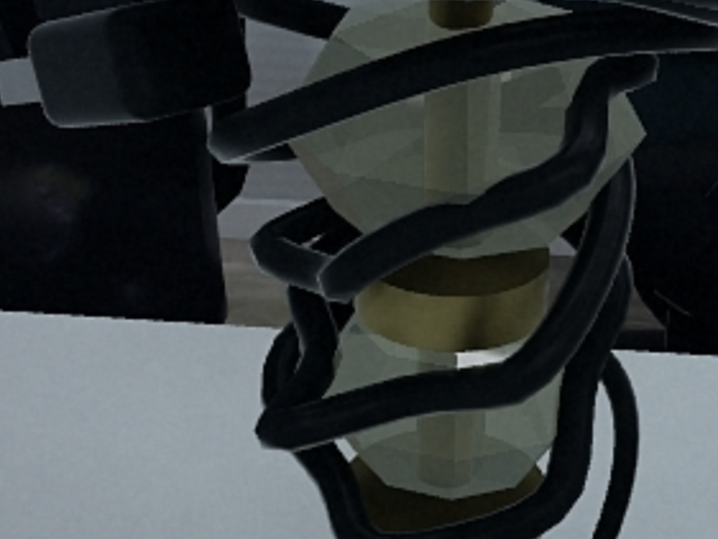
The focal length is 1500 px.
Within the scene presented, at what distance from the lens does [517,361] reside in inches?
7.13

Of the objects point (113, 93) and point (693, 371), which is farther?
point (693, 371)

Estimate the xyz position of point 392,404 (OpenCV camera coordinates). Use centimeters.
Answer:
(0.4, 1.7, 19.3)

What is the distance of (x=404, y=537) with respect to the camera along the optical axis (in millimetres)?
199

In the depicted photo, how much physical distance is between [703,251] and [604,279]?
1.15 meters

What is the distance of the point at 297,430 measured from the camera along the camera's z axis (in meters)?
0.19

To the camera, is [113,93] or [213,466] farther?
[213,466]

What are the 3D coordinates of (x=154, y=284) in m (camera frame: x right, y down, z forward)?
(-0.163, 0.012, 1.218)

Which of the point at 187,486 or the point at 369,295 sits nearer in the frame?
the point at 369,295

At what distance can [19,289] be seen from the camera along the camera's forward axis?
1209mm

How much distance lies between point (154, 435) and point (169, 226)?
35.63 inches

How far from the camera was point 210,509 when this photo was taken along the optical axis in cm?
36.0

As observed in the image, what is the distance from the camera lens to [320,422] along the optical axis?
0.19 m

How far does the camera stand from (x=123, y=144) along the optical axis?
143.1cm

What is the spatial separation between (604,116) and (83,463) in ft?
0.77

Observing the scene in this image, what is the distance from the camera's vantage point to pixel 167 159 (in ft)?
4.60

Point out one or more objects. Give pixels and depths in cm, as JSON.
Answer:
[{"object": "table lamp", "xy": [443, 144], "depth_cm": 17.5}]

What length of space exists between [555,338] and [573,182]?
0.069 ft
